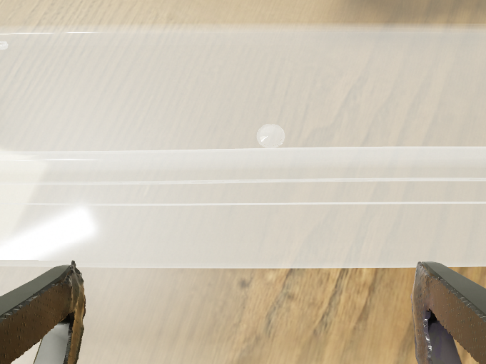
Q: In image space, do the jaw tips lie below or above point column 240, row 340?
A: In the shot, the jaw tips are above point column 240, row 340.
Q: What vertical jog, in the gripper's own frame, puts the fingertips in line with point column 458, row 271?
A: The up/down offset of point column 458, row 271 from the tool axis, in the end effector's frame, is 3.1 cm down.
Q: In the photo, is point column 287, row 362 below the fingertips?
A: Yes.
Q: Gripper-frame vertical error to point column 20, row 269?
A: The TCP, moving up or down in gripper coordinates to center on point column 20, row 269, needs to go 3.1 cm down.
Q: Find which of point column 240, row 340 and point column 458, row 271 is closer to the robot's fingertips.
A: Between point column 240, row 340 and point column 458, row 271, the closer to the fingers is point column 240, row 340.
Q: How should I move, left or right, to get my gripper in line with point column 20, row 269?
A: Aligning the TCP with point column 20, row 269 requires a shift to the left.
